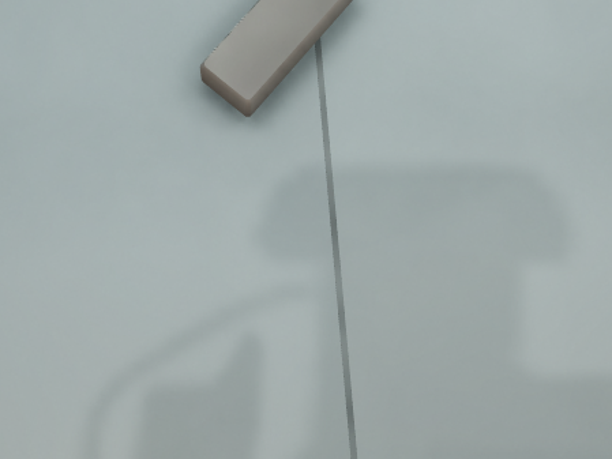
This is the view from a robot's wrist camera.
From where this photo was taken, how far away is the spot at pixel (357, 142)?
A) 0.249 meters B) 0.125 meters C) 0.176 meters
-> A
I'd like the distance from the camera to the grey-brown block at (270, 44).
A) 0.159 meters B) 0.240 meters
-> B
What's the range from the camera to the spot at pixel (511, 361)?
A) 0.239 meters B) 0.080 meters C) 0.139 meters
-> A
Depth estimate for the spot at pixel (316, 125), please.
A) 0.249 meters B) 0.035 meters C) 0.067 meters D) 0.129 meters
-> A
Tell me the distance between the grey-brown block at (270, 44) and the spot at pixel (320, 432).
A) 0.112 meters B) 0.160 meters C) 0.231 meters
-> A
How far away does the spot at pixel (485, 436) sit from the point where this was shot?
A) 0.234 meters B) 0.064 meters C) 0.099 meters D) 0.152 meters
-> A
Distance of the spot at pixel (8, 111) from camera < 0.18 meters?
A) Yes B) No
-> B
